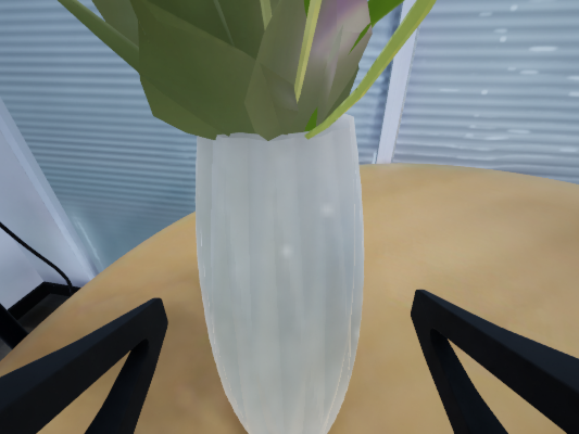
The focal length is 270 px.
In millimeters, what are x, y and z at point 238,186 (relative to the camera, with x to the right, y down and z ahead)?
(-13, -8, 69)

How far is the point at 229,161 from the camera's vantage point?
2.65 inches

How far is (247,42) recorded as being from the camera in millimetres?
55

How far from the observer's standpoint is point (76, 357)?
0.213 feet

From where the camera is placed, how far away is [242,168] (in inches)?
2.67

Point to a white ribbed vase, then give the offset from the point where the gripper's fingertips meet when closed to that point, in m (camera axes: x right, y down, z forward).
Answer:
(275,273), offset (-0.005, -0.019, -0.030)

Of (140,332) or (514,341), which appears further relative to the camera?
(140,332)

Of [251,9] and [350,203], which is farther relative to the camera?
[350,203]

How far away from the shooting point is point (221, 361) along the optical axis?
0.369 ft

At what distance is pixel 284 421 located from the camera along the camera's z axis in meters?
0.118

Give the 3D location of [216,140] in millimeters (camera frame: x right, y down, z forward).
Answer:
(-18, -19, 68)

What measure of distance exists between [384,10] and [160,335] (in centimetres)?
11.9

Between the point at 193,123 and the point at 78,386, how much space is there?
2.69 inches

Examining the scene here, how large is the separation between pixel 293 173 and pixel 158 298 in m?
0.075

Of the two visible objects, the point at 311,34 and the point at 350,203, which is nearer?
the point at 311,34

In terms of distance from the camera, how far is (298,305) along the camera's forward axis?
8.2 centimetres

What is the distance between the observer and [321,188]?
70 millimetres

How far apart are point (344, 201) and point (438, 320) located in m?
0.054
